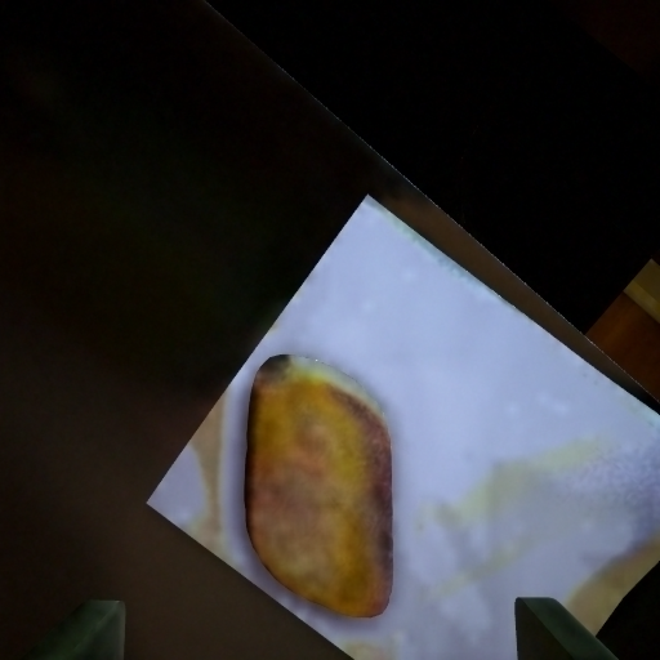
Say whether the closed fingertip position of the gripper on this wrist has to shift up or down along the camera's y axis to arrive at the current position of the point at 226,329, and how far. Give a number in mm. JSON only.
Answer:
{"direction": "up", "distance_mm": 65}

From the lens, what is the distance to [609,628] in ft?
0.553

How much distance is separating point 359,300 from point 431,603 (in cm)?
13.1

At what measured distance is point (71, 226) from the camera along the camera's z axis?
0.186m

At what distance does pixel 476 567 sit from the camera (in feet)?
0.553

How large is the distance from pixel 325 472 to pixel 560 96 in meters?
0.572

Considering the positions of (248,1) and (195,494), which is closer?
(195,494)

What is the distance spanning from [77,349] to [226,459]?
0.083m

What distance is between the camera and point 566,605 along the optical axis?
16.6cm

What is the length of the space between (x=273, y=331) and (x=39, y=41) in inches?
7.26

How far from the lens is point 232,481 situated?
17.2 cm

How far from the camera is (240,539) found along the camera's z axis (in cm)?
16.9

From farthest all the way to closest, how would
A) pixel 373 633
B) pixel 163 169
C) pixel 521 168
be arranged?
pixel 521 168 → pixel 163 169 → pixel 373 633

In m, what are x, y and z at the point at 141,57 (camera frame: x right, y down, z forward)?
(-0.092, -0.133, 0.196)

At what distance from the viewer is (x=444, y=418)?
0.574ft

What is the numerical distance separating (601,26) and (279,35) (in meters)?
0.486

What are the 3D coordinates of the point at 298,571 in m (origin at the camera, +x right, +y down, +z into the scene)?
(-0.013, 0.098, 0.162)

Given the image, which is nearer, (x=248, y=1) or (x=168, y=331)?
(x=168, y=331)

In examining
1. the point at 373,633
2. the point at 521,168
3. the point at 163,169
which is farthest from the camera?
the point at 521,168

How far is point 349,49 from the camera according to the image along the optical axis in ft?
1.679

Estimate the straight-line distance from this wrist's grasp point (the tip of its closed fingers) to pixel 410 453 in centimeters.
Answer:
9.1

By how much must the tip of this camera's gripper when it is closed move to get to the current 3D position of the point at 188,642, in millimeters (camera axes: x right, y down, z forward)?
(-57, 65, 75)

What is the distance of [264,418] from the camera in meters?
0.169

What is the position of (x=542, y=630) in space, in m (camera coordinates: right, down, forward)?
(0.037, 0.053, 0.071)

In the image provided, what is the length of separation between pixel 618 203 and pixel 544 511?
47.6cm

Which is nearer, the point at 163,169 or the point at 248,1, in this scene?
the point at 163,169

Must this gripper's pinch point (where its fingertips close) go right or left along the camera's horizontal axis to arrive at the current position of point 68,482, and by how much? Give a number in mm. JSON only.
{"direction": "left", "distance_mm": 111}
